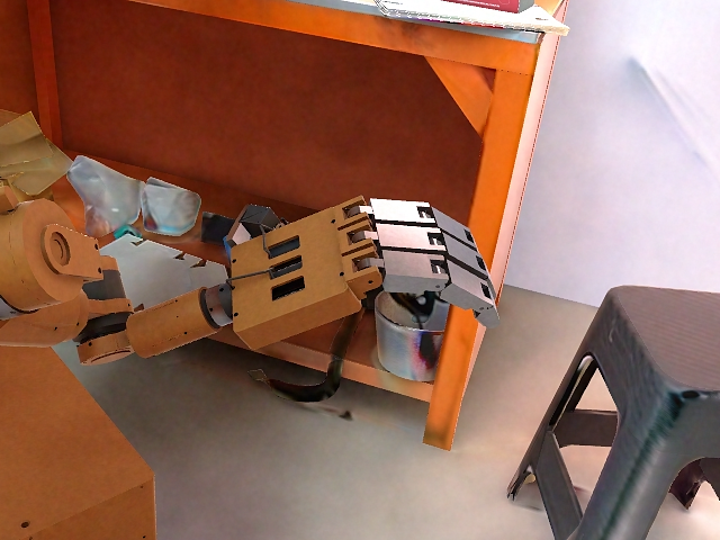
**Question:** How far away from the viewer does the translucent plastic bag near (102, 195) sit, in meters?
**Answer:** 1.90 metres

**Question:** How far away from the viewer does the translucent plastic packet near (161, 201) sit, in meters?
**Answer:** 1.86 metres

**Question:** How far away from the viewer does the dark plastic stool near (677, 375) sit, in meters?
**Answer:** 1.04 metres

